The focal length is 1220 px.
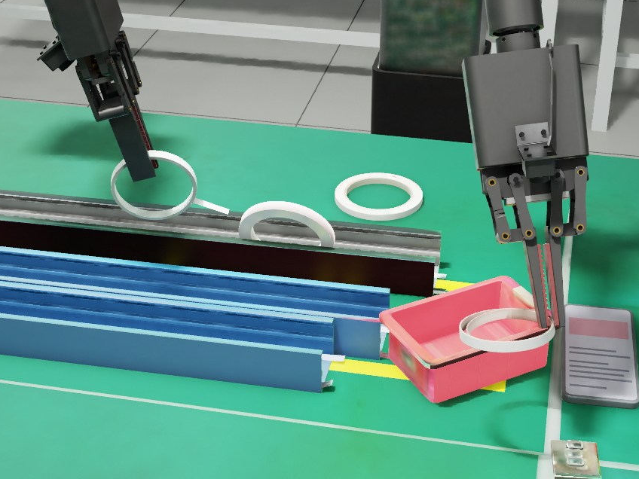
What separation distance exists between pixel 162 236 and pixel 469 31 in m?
0.60

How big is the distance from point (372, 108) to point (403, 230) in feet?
1.60

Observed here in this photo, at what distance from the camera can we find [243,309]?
1183 millimetres

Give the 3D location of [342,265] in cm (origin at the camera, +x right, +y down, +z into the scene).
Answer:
(2.4, 2.7, 127.7)

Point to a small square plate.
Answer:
(564,453)

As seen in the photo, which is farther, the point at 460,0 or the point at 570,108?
the point at 460,0

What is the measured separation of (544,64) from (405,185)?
47.6 cm

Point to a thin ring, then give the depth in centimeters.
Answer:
[531,316], 105.6 centimeters

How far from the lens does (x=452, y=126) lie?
1743 millimetres

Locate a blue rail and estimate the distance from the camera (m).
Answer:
[269, 345], 1.131 m

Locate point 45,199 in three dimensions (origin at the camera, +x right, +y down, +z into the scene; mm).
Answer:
(-308, -45, 1384)

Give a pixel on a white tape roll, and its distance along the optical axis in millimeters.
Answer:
[342,198], 1446 millimeters

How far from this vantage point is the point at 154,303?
1193 millimetres

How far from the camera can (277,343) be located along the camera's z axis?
1196mm

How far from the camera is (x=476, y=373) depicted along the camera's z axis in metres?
1.13

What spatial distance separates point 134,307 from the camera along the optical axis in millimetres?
1209

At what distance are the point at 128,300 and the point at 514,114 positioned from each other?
426 mm

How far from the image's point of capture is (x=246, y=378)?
115.0cm

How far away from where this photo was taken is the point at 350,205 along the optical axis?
1.43 m

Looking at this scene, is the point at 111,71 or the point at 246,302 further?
the point at 246,302

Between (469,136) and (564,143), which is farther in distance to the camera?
(469,136)
